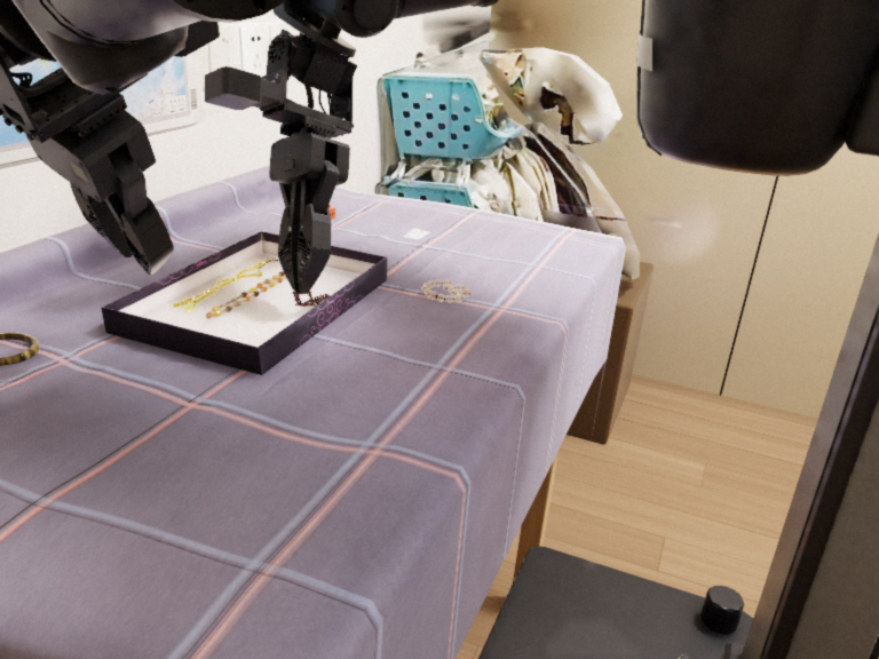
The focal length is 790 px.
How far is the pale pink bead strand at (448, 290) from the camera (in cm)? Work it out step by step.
True span ≈ 6.4 cm
Endpoints: (421, 287), (471, 294)
Span in the image = √((471 − 421)² + (294 − 287)²) = 50 px
Distance from the camera = focal length × true span ÷ span in the image = 790 × 6.4 ÷ 50 = 101.1 cm
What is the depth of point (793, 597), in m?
0.78
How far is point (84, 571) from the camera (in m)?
0.52
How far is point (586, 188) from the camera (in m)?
1.93
